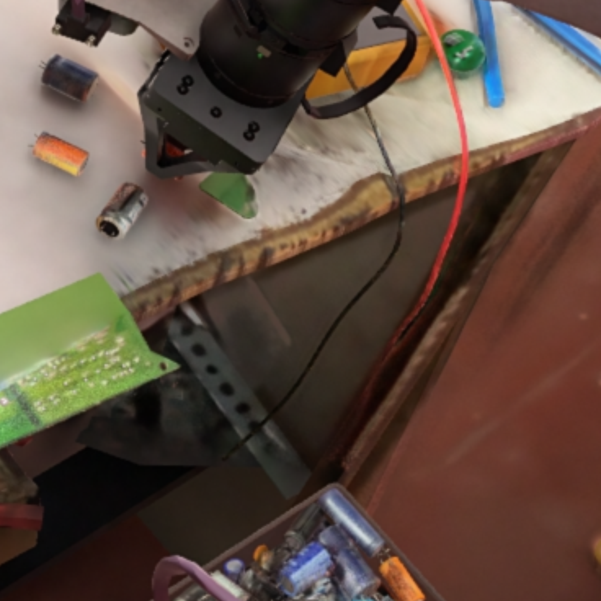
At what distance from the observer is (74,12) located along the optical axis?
1071mm

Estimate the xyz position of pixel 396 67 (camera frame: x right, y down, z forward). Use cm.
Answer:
(4.5, -11.1, 109.1)

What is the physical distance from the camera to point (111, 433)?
172.5cm

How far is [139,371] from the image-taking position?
1100 mm

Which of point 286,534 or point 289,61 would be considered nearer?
point 289,61

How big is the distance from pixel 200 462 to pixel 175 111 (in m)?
0.685

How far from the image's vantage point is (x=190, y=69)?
1.074 m

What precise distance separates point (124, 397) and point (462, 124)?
57.9 centimetres

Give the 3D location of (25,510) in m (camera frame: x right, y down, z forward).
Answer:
(-0.144, 0.110, 1.198)

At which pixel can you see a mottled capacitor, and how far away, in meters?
(120, 204), 1.137 meters

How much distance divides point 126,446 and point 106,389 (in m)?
0.625

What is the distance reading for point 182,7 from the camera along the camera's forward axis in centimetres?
108.2

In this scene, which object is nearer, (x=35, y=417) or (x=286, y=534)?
(x=35, y=417)

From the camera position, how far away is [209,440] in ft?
5.664

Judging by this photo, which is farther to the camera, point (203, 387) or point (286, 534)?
point (203, 387)

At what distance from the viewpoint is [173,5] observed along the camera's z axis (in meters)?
1.081

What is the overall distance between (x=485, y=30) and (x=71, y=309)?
30.9 centimetres

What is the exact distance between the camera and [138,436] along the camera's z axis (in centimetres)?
170.3
